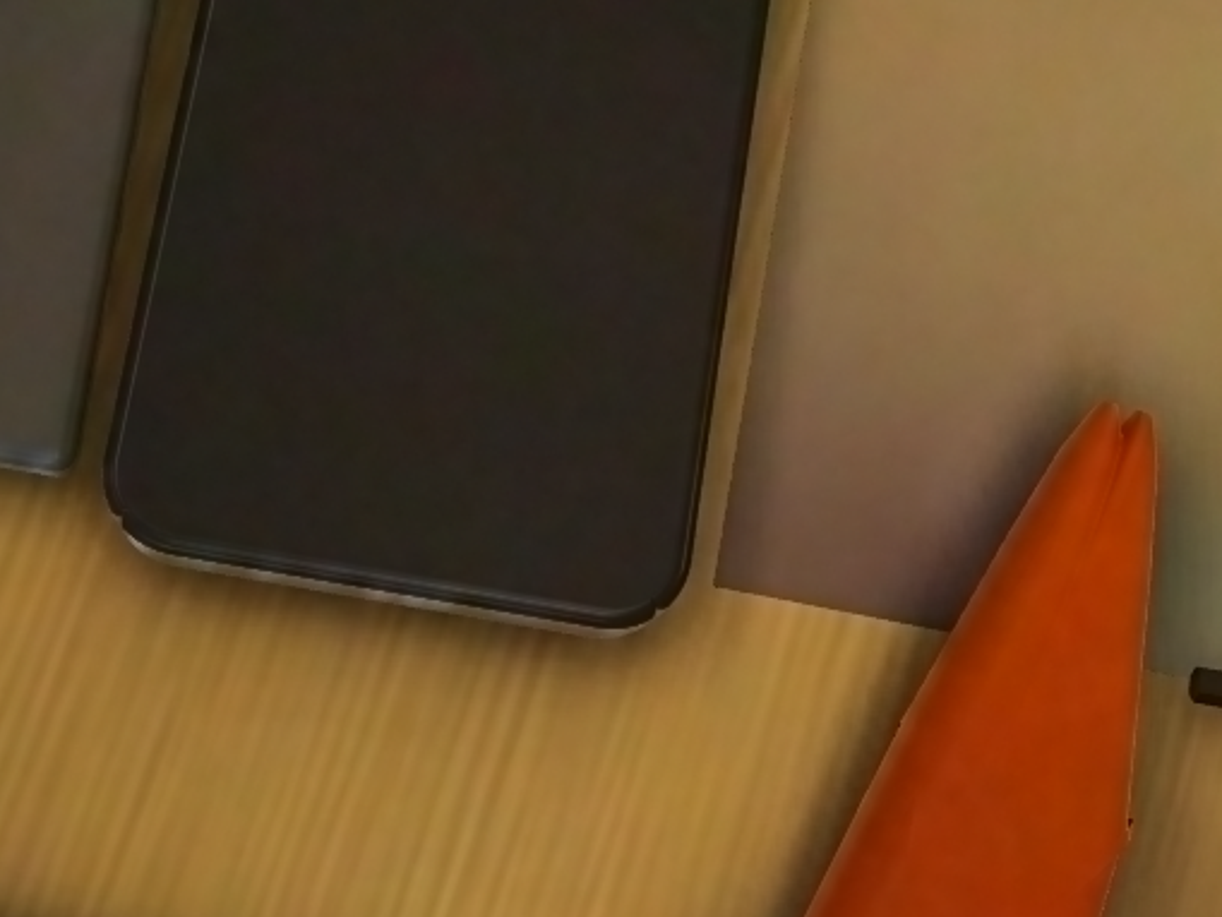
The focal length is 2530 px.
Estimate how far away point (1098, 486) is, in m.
0.255
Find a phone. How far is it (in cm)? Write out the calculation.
Location: (442, 210)
Edge pixels: (194, 23), (751, 135)
Size in the image = sqrt((751 - 194)**2 + (135 - 23)**2) = 568 px
Physical size ~ 5.9 cm
Depth = focal length * physical size / size in the image = 2530 * 5.9 / 568 = 26.3 cm
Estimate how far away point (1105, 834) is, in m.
0.247
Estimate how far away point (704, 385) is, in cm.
25.8
